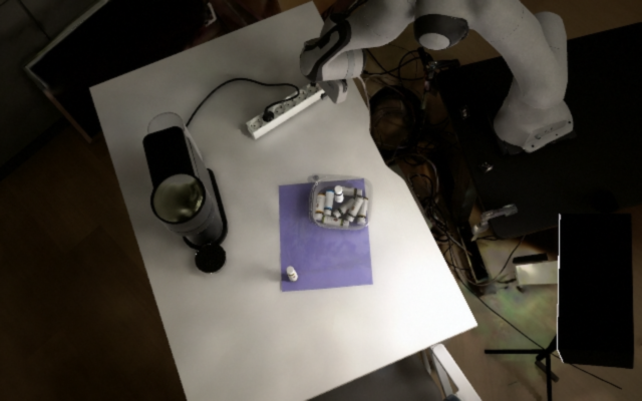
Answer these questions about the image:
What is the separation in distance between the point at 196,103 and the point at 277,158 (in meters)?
0.339

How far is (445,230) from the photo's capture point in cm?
261.3

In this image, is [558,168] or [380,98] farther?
[380,98]

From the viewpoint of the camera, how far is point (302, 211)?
1.978m

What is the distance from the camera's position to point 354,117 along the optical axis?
2083mm

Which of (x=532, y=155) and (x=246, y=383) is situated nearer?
(x=246, y=383)

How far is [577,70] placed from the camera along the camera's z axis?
2.066m

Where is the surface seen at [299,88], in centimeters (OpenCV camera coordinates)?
(-6.9, -35.7, 214.1)

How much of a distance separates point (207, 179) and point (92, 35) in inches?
45.56

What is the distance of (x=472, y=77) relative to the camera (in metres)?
2.076

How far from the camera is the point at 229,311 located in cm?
188.4

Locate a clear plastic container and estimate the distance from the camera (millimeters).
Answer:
(360, 216), 1896 millimeters

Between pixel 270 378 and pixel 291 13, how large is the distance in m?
1.197

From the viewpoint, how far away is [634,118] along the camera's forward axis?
1992 millimetres

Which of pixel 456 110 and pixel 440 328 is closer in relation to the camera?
pixel 440 328

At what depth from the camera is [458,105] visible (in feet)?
6.696

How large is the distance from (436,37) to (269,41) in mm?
884

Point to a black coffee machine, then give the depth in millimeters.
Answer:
(197, 201), 1681 millimeters

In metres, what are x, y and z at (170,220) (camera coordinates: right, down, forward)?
(-0.377, 0.049, 1.676)

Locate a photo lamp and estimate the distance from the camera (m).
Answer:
(592, 327), 1.421 m
